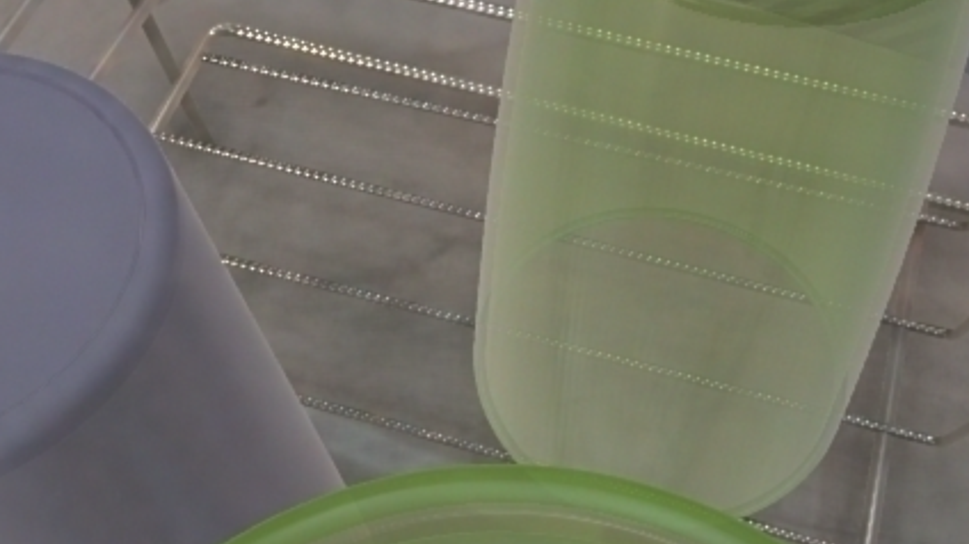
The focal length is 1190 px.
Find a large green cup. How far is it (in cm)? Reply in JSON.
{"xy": [746, 1], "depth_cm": 14.0}
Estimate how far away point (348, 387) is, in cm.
30.1
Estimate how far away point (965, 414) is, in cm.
29.6
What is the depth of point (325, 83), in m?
0.315
